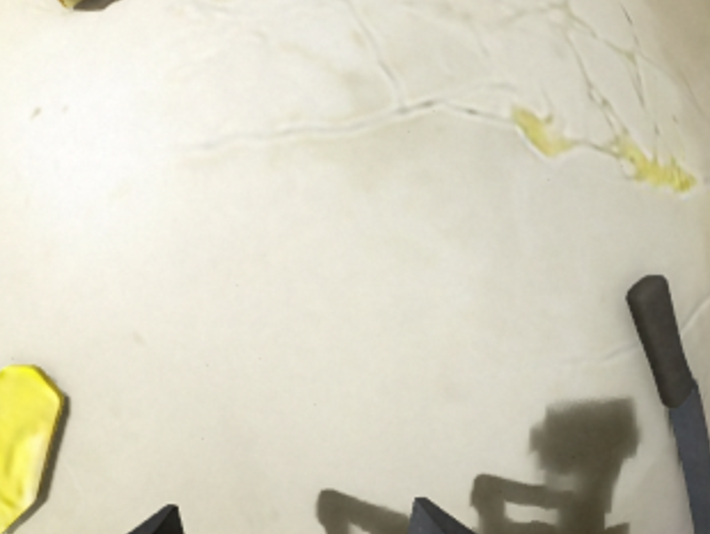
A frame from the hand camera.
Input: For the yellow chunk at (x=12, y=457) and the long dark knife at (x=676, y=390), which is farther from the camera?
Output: The long dark knife
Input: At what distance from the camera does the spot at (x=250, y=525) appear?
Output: 15.8 cm
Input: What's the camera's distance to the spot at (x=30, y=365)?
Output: 14.4 cm
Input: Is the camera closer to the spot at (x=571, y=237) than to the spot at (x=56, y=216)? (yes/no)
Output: No
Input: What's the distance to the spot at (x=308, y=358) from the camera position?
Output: 16.2 cm
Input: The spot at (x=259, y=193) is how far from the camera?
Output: 16.0 cm
